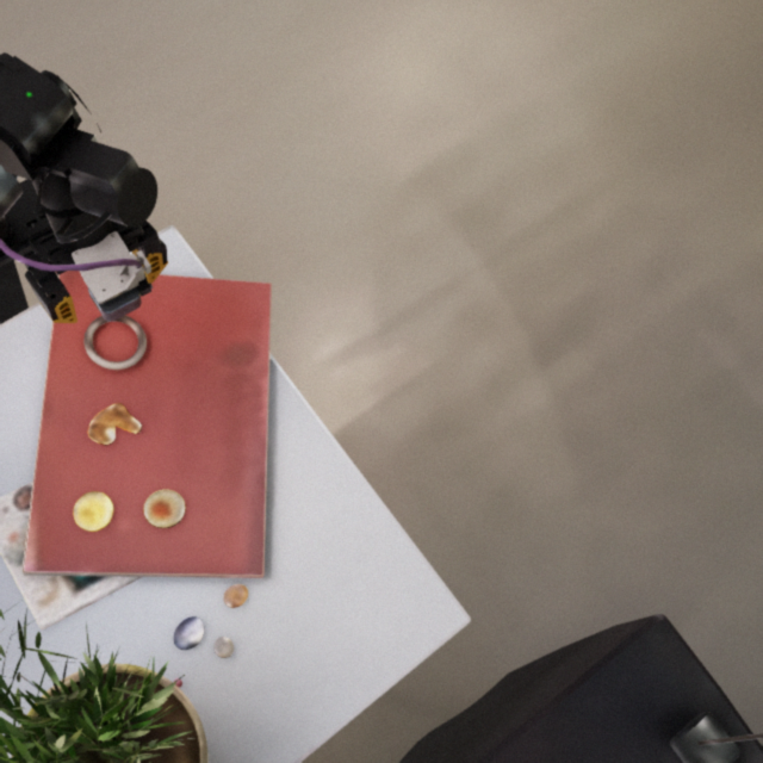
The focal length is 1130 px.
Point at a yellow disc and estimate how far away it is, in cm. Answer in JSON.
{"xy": [88, 513], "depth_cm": 126.5}
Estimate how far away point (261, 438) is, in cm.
133.2
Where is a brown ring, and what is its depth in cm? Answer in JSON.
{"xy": [98, 323], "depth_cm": 134.5}
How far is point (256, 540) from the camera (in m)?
1.286
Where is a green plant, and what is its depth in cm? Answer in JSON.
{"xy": [110, 724], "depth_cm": 98.3}
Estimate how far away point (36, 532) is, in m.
1.251
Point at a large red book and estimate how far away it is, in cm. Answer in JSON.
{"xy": [205, 425], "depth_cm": 132.8}
